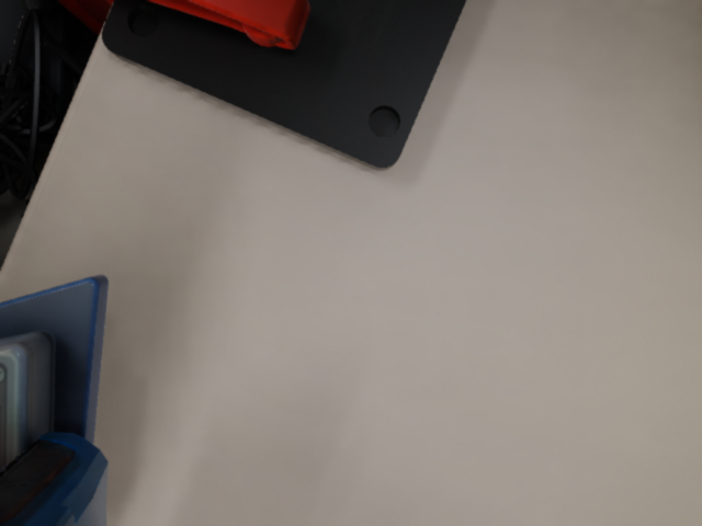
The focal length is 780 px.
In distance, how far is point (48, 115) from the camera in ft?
0.99

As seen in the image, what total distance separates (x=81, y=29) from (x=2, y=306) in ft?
0.59

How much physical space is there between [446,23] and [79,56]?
0.530 ft

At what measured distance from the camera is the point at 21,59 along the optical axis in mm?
307

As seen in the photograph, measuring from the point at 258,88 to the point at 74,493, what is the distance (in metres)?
0.14

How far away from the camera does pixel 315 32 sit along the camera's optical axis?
0.803ft

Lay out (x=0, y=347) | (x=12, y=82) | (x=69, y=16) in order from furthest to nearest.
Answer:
(x=69, y=16) > (x=12, y=82) > (x=0, y=347)

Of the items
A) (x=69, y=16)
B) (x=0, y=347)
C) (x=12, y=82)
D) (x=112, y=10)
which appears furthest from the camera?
(x=69, y=16)

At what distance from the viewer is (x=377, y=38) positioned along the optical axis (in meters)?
0.24

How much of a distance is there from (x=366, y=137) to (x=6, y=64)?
15.1 centimetres

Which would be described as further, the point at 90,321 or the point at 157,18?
the point at 157,18

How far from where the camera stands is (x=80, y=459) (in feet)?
0.52

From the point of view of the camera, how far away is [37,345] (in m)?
0.17

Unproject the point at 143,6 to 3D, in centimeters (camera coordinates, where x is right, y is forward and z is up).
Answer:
(-6.5, 24.5, 8.0)

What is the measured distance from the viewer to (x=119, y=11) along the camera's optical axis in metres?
0.24

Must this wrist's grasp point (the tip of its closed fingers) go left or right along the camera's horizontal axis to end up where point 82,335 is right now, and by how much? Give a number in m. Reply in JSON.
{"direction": "right", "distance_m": 0.023}

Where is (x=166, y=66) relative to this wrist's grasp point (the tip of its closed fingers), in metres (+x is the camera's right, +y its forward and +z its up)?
(0.027, 0.065, 0.107)

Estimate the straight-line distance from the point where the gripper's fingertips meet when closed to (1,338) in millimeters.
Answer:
29

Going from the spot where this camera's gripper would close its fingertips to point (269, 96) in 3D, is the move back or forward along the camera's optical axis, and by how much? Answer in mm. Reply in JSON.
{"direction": "forward", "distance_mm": 66}

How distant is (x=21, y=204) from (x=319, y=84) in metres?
0.15

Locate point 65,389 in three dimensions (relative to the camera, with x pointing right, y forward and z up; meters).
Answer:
(-0.067, 0.183, -0.030)

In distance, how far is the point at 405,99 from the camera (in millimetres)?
246

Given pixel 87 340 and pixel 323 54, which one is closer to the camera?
pixel 87 340

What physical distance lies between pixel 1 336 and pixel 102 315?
2.3 centimetres

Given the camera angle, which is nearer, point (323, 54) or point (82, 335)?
point (82, 335)

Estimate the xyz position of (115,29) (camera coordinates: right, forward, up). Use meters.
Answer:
(-0.073, 0.244, 0.073)

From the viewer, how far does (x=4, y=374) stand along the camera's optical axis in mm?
165
